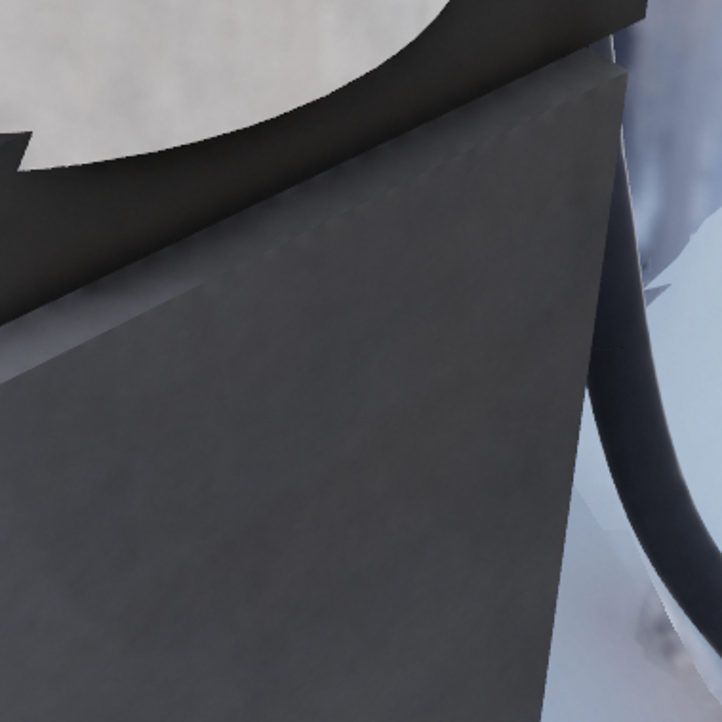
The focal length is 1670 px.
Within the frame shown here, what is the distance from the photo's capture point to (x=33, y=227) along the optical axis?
8.59 inches

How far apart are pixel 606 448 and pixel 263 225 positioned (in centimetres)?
15.0

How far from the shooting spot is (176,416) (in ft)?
0.796

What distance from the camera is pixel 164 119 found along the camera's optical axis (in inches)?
8.41

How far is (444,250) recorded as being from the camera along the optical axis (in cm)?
26.6

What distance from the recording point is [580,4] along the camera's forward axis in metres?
0.273

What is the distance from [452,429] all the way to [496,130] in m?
0.061

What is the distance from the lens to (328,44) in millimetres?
224

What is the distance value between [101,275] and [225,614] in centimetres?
7.3

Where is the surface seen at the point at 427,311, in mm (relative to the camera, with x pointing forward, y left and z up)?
(272, -11, 8)

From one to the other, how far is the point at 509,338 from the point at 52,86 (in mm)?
112

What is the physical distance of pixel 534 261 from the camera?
0.938ft

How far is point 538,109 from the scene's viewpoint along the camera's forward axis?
0.870 feet

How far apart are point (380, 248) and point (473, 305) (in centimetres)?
3.2

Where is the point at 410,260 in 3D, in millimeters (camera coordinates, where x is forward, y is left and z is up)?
(261, -8, 16)

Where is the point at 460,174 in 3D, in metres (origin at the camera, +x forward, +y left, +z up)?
(0.258, -0.015, 0.029)

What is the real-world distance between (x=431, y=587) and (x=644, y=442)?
68 mm

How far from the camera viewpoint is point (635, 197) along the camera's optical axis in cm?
39.3
